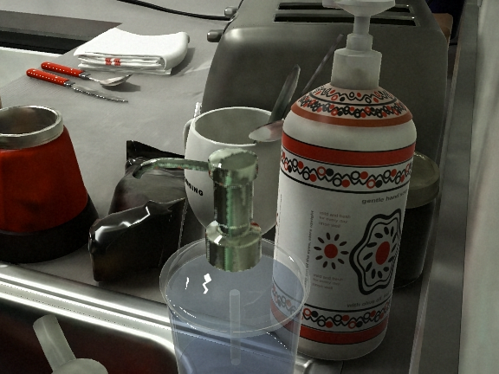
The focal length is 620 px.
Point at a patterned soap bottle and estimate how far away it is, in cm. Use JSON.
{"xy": [335, 194], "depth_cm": 40.3}
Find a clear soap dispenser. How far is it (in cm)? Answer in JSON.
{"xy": [239, 330], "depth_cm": 32.3}
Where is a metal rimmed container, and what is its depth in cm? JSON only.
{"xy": [24, 131], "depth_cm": 59.5}
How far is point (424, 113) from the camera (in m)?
0.588
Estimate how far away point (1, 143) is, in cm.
53.3
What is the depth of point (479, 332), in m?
0.269
